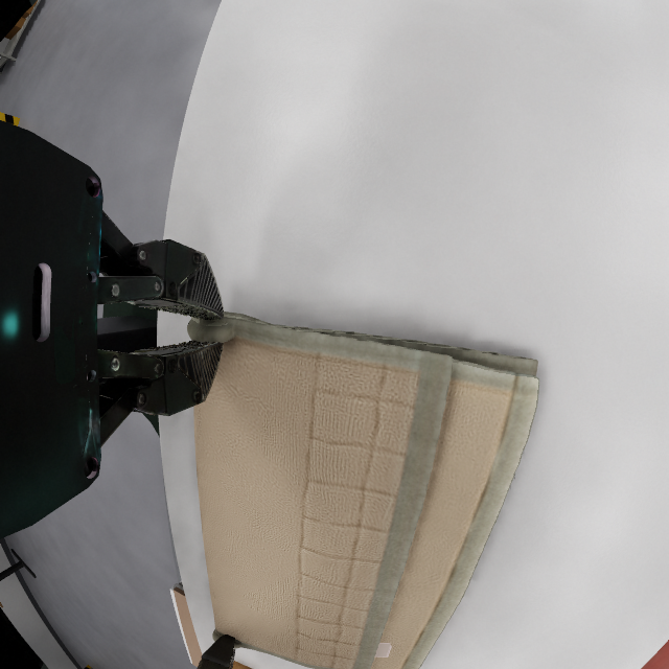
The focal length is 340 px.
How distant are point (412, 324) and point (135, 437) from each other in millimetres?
1542

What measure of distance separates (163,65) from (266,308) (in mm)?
1692

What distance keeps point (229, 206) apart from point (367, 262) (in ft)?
0.348

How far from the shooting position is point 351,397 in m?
0.181

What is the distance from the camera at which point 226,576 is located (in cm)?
23.0

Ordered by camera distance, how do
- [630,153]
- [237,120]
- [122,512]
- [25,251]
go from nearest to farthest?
[25,251], [630,153], [237,120], [122,512]

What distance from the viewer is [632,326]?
157 millimetres

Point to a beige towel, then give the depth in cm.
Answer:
(314,455), 18.9 cm

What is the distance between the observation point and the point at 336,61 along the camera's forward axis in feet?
0.615

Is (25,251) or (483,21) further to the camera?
(483,21)

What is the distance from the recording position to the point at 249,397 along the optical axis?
198mm

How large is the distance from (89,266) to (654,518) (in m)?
0.360

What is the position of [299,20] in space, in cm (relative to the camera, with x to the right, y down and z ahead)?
(-2.8, -24.7, 18.9)

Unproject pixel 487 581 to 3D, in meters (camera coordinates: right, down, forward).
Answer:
(0.118, 0.191, 0.199)

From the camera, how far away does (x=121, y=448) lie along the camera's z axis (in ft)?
4.474

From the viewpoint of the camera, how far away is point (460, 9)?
15.7cm

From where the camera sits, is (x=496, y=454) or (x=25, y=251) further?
(x=496, y=454)

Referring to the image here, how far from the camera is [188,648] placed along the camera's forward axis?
821mm
